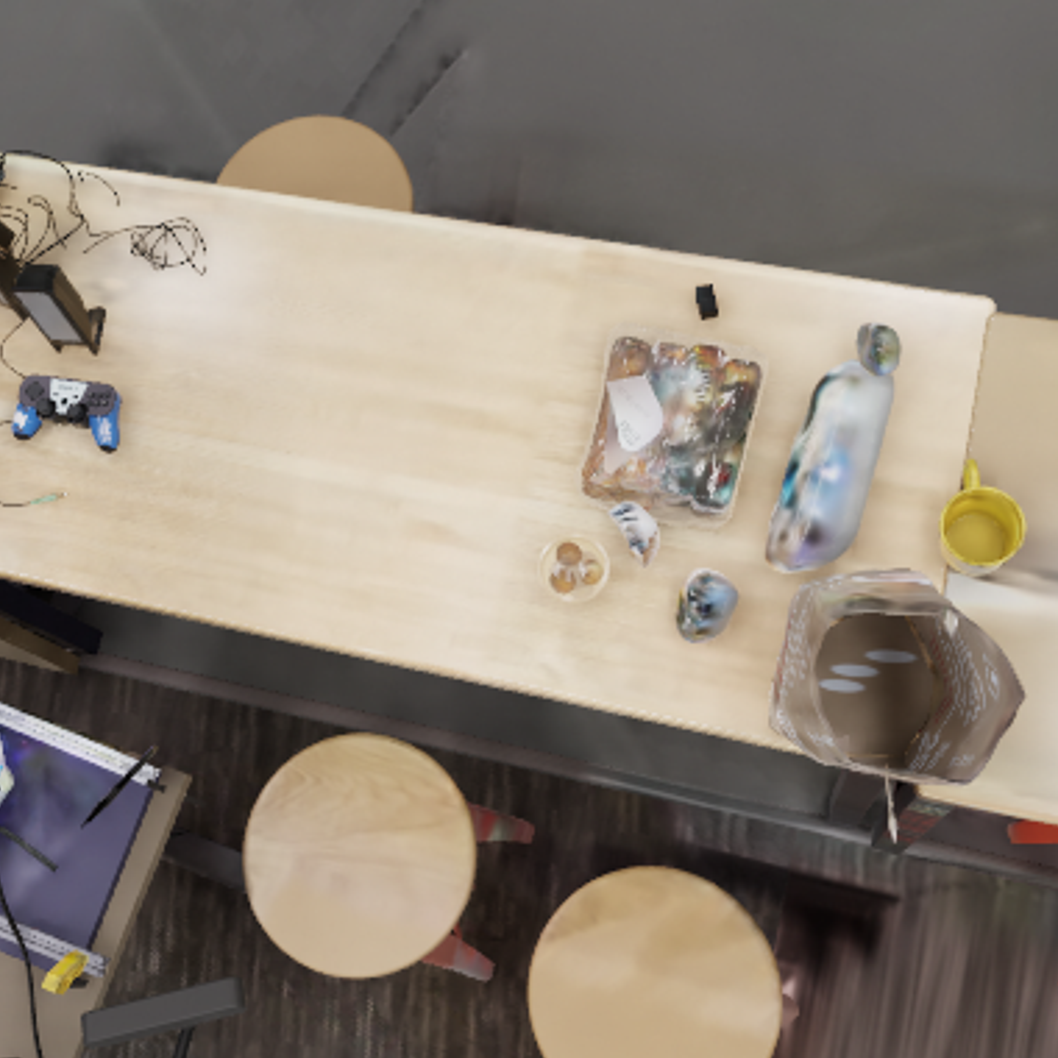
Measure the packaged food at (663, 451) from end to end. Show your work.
True size ~ 28.7 cm
Opposite edges: (637, 561), (692, 334)
Size in the image = sqrt((692 - 637)**2 + (561 - 334)**2) = 234 px
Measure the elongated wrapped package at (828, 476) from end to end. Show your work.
True size ~ 30.3 cm
Opposite edges: (801, 570), (874, 323)
Size in the image = sqrt((874 - 801)**2 + (570 - 323)**2) = 258 px
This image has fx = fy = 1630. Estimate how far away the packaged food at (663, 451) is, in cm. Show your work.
Distance = focal length * true size / size in the image = 1630 * 28.7 / 234 = 199.9 cm
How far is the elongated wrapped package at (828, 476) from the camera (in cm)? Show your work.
Distance = focal length * true size / size in the image = 1630 * 30.3 / 258 = 191.4 cm
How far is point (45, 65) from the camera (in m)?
3.557
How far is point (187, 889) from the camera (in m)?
2.991
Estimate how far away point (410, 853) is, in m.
2.270
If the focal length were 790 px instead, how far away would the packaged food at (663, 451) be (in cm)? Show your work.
Distance = focal length * true size / size in the image = 790 * 28.7 / 234 = 96.9 cm
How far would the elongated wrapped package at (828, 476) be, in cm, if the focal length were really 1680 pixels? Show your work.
Distance = focal length * true size / size in the image = 1680 * 30.3 / 258 = 197.3 cm
